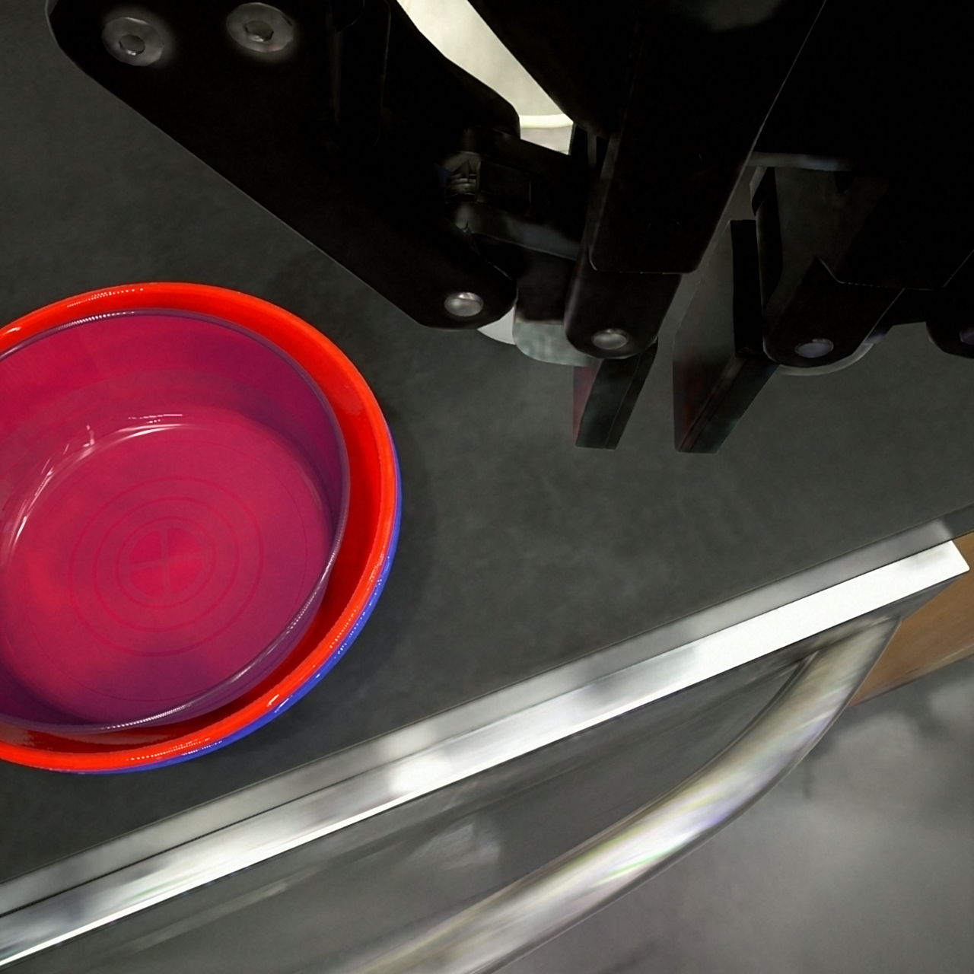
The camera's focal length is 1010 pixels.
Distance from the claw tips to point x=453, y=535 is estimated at 0.154 metres.
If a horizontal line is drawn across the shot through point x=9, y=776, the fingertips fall above it.
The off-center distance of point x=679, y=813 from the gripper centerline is 0.051 metres right.
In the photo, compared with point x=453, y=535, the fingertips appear higher.
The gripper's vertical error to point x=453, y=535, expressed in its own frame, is 0.021 metres up.
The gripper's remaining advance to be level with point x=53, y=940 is 0.186 metres.
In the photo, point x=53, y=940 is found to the left of the gripper.
